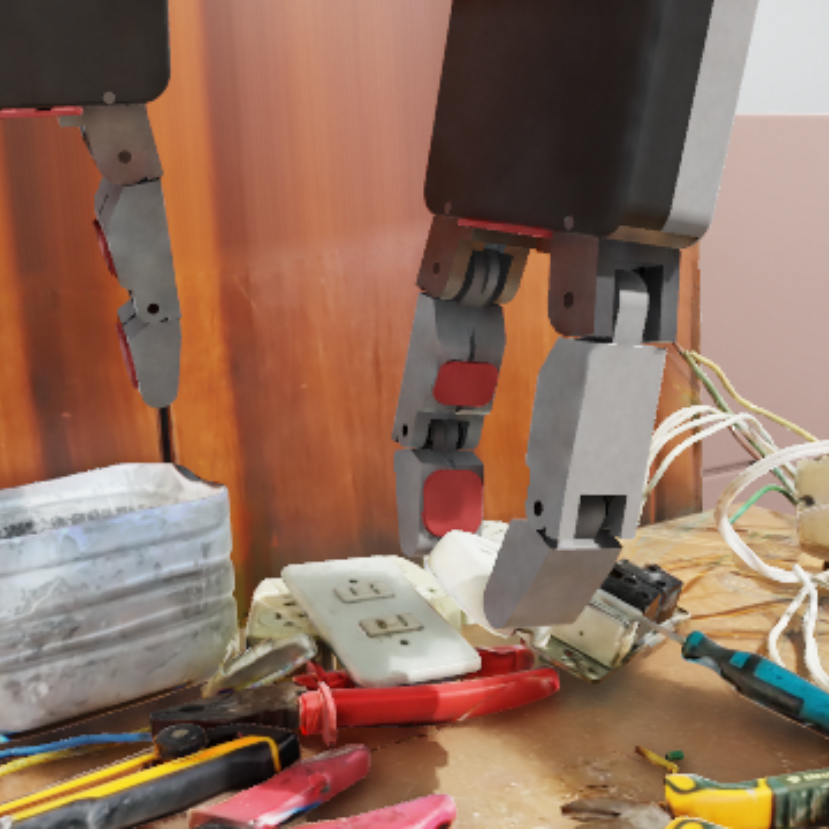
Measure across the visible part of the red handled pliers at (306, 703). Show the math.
Real size ≈ 20.4 cm
Endpoints: (149, 715), (559, 684)
Size in the image = √((559 - 149)² + (715 - 684)²) = 411 px
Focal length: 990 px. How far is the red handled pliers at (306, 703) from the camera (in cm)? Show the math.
Distance from the camera = focal length · real size / size in the image = 990 · 20.4 / 411 = 49.1 cm
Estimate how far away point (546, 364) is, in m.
0.366
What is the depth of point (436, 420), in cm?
46.6
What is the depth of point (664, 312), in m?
0.355
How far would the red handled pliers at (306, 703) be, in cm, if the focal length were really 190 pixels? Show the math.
Distance from the camera = focal length · real size / size in the image = 190 · 20.4 / 411 = 9.4 cm
